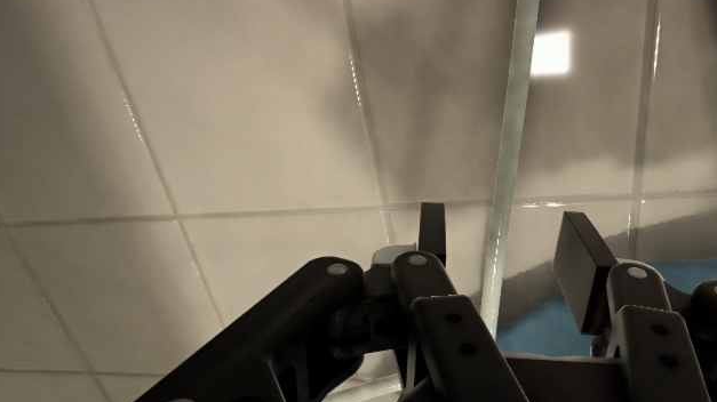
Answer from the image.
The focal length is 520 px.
Question: How far off is the spot at <715, 62> from the fingertips in each gripper direction? Measure in millimetres.
Answer: 82 millimetres right, then 47 millimetres up, then 49 millimetres forward.

Question: Determine the left-right offset of the white hanger seen at <526, 33> from the fingertips. Measure in millimetres.
Answer: 9 millimetres right.

Question: How far laterally do the gripper fingers have to travel to be aligned with the spot at <81, 190>? Measure in millimetres.
Answer: 204 millimetres left.

